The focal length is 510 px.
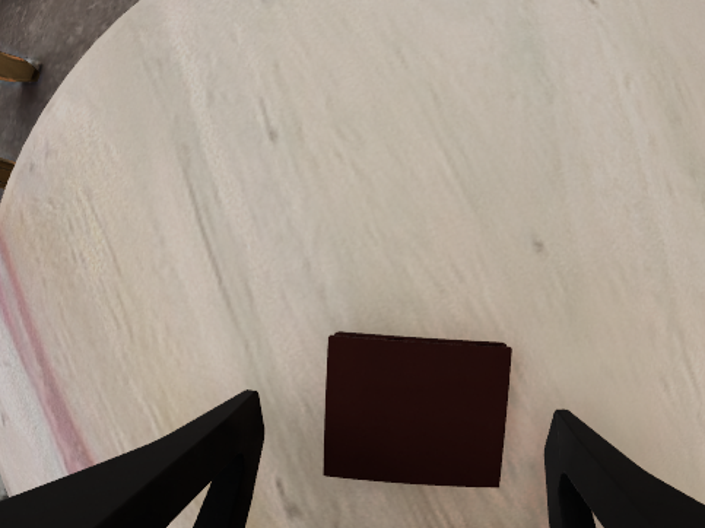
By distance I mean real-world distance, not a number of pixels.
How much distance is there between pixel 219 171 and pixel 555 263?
0.09 metres

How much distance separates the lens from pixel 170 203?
13.9 cm

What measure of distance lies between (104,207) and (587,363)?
0.472 ft

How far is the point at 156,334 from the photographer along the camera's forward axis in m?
0.14

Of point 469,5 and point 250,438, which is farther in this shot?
point 469,5

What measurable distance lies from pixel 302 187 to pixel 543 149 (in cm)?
6.4

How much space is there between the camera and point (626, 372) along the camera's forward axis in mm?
120

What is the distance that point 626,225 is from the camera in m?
0.12

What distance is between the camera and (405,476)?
0.12 meters

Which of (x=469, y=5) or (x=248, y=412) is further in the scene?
(x=469, y=5)

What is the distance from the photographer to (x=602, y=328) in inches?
4.77

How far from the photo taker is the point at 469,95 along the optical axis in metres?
0.13

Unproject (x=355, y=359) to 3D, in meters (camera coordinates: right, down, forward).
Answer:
(0.000, 0.023, 0.121)

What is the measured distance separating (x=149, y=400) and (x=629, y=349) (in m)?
0.14

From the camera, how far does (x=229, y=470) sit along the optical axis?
10.2 centimetres

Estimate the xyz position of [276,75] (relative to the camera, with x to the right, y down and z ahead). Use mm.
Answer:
(-22, -52, 135)

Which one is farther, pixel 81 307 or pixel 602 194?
pixel 81 307
